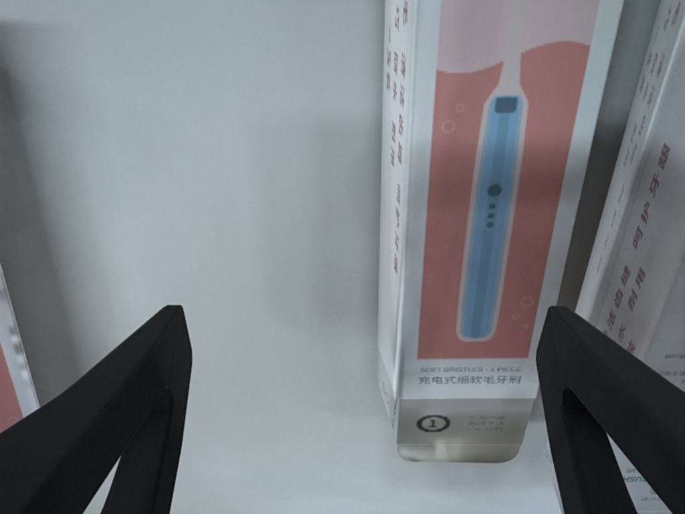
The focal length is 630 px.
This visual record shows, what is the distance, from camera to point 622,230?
0.590ft

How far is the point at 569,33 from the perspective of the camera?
14.8cm

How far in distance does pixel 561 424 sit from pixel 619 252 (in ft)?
0.304

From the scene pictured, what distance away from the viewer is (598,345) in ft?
0.318

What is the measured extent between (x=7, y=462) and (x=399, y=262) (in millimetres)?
133

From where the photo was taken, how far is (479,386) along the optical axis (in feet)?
0.702

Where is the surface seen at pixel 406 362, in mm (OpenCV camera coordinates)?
(21, 35, 208)

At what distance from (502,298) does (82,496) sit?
0.143 meters

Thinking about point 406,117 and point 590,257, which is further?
point 590,257

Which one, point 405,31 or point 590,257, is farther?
point 590,257

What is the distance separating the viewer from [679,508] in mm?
73

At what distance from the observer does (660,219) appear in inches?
6.34

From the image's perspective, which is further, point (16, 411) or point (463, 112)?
point (16, 411)

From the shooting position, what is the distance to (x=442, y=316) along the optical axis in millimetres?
197

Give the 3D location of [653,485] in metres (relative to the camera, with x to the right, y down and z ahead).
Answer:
(0.039, 0.028, 0.079)

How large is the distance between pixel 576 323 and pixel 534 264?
3.27 inches

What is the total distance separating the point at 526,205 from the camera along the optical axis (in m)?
0.175
